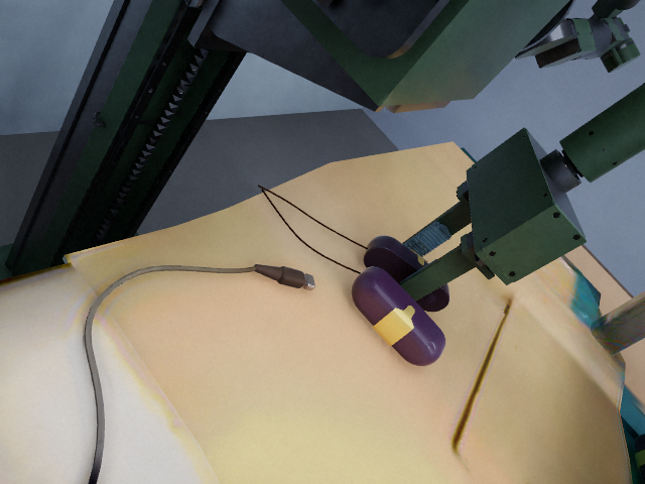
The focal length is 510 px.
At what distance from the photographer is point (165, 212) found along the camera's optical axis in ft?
5.26

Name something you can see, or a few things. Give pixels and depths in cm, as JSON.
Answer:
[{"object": "purple plastic gadget", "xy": [390, 301], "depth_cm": 43.8}, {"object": "dark cable", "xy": [90, 351], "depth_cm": 27.9}, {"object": "cable plug", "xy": [308, 281], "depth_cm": 42.8}]

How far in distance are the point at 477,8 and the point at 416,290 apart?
0.817 ft

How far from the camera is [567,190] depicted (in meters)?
0.43

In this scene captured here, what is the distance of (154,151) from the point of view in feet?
2.52

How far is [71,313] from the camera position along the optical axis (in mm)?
291

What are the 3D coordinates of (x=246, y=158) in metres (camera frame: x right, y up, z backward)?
(-0.311, 0.340, -2.079)

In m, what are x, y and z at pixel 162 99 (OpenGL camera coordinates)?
(-0.214, 0.191, -0.680)

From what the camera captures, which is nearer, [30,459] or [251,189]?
[30,459]

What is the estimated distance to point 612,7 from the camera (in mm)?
929

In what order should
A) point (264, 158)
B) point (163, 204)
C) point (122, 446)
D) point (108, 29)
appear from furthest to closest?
point (264, 158), point (163, 204), point (108, 29), point (122, 446)

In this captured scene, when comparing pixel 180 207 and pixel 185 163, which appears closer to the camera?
pixel 180 207

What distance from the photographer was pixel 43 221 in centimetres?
80.4

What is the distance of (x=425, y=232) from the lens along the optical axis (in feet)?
1.73

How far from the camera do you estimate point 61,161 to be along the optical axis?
2.431ft

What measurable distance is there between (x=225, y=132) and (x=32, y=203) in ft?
4.46

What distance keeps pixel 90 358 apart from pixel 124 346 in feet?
0.08

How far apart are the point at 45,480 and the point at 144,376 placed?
73 mm
